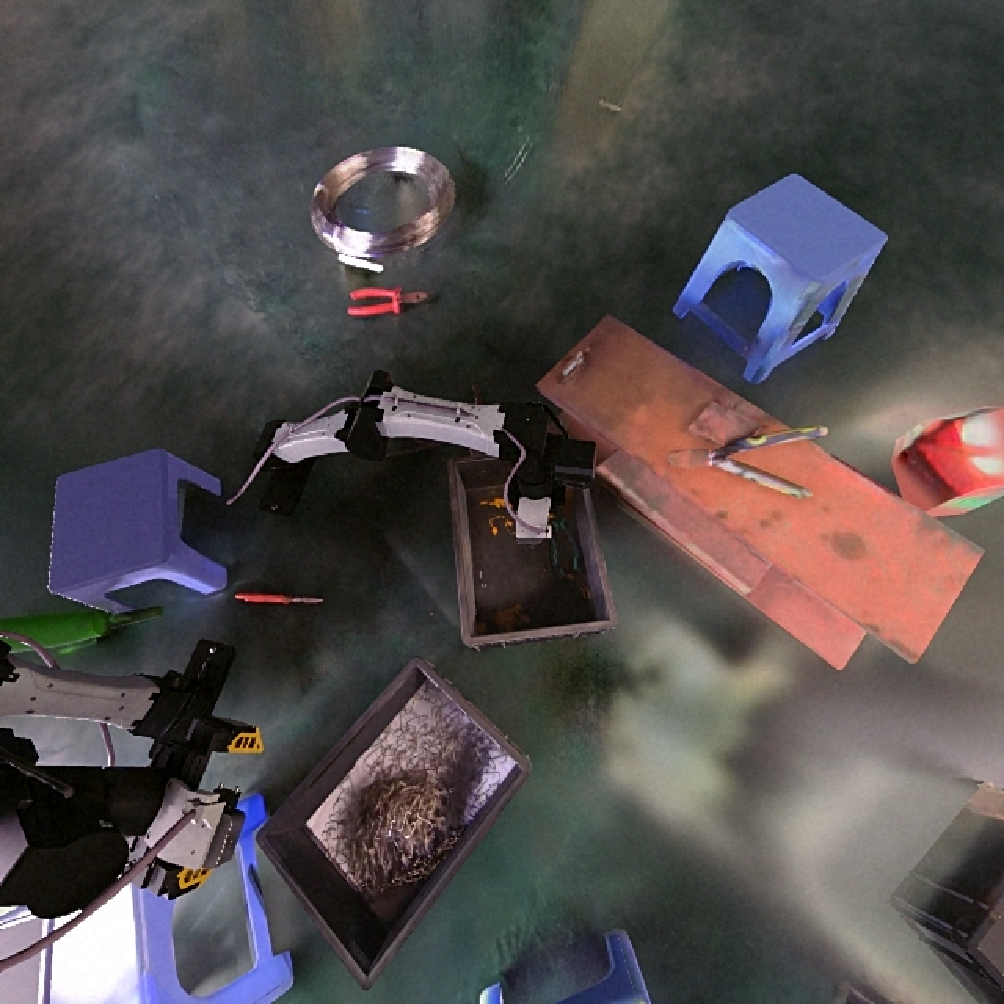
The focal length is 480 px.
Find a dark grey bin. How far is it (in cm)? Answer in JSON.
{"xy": [344, 912], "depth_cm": 68.2}
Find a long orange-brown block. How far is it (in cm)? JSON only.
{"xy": [852, 523], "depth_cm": 73.3}
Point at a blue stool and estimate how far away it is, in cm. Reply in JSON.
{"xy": [98, 532], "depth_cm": 82.0}
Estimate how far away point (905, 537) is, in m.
0.72
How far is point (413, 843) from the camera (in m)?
0.71
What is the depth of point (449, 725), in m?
0.82
